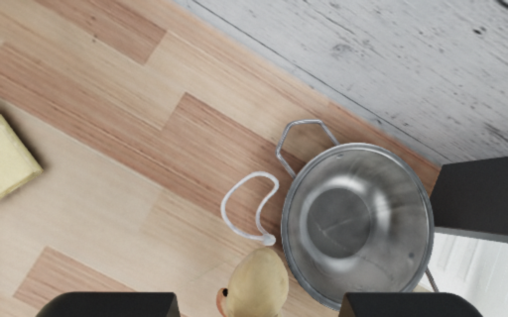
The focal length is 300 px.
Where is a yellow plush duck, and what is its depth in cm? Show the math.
Pixel: (265, 271)
Opposite edges: (228, 282), (288, 282)
Span in the image = 288 - 228 = 60 px
Actual span ≈ 2.7 cm
Distance = focal length · actual span / span in the image = 300 · 2.7 / 60 = 13.5 cm
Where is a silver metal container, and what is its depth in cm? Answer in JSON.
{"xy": [327, 207], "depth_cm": 20.7}
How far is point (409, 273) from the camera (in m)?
0.185
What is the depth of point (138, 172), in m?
0.187
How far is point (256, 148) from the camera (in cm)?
20.4
